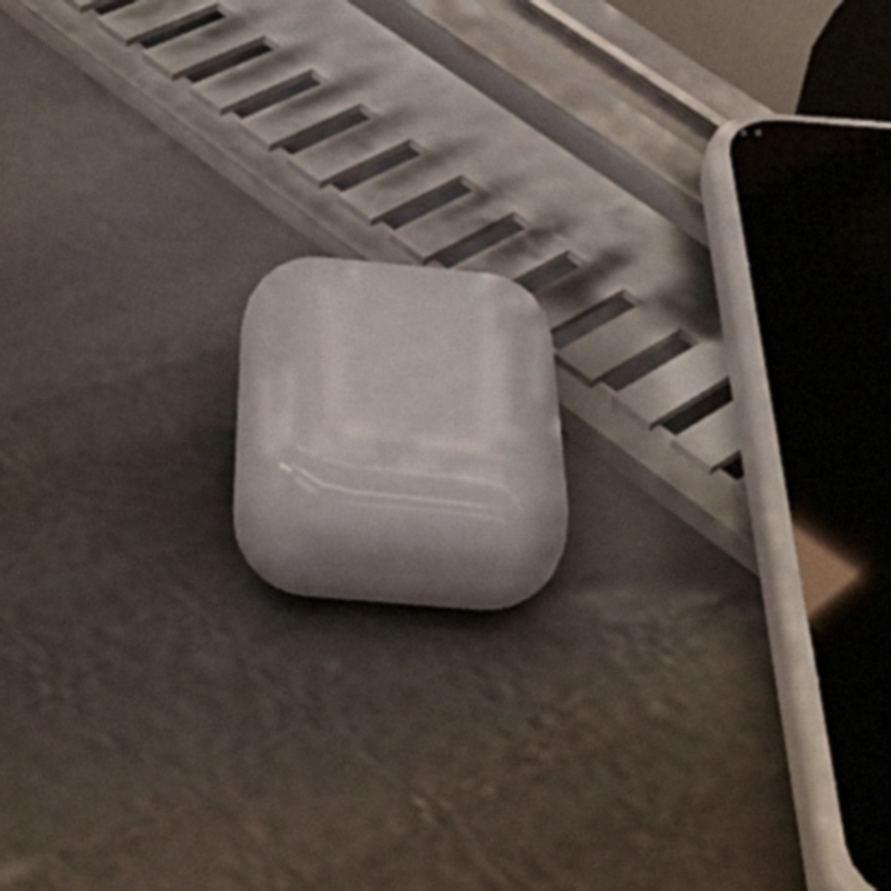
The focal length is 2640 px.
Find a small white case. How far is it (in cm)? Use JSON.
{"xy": [431, 366], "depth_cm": 33.8}
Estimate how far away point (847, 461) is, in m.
0.347
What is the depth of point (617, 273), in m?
0.386
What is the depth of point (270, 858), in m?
0.303
